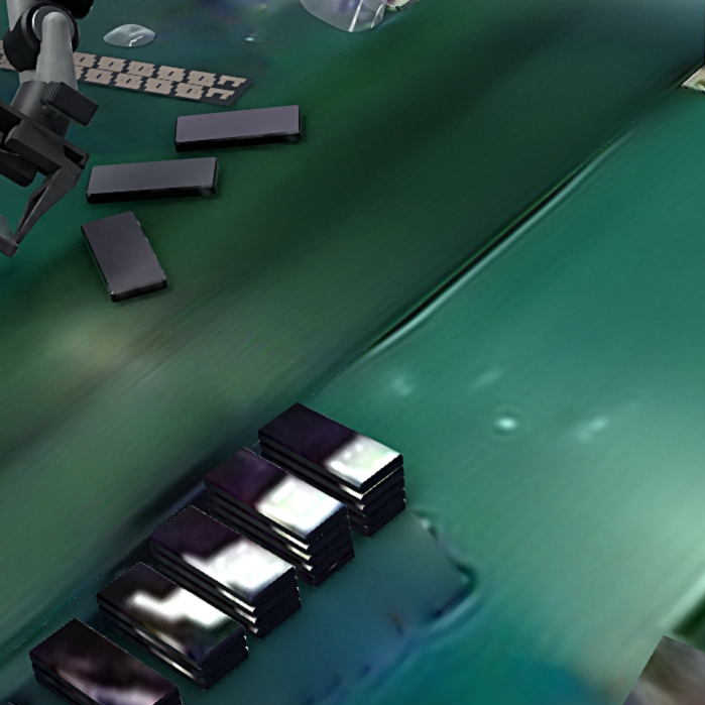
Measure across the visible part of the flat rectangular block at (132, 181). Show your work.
Real size ≈ 12.6 cm
Endpoints: (87, 185), (217, 175)
Size in the image = √((217 - 87)² + (185 - 175)²) = 130 px
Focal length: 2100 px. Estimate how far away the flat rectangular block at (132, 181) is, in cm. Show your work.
Distance = focal length · real size / size in the image = 2100 · 12.6 / 130 = 203.5 cm
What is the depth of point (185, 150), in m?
2.07
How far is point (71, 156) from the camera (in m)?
1.89
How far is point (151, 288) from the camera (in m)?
1.88
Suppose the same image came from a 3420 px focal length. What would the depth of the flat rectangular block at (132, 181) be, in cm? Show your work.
Distance = focal length · real size / size in the image = 3420 · 12.6 / 130 = 331.5 cm
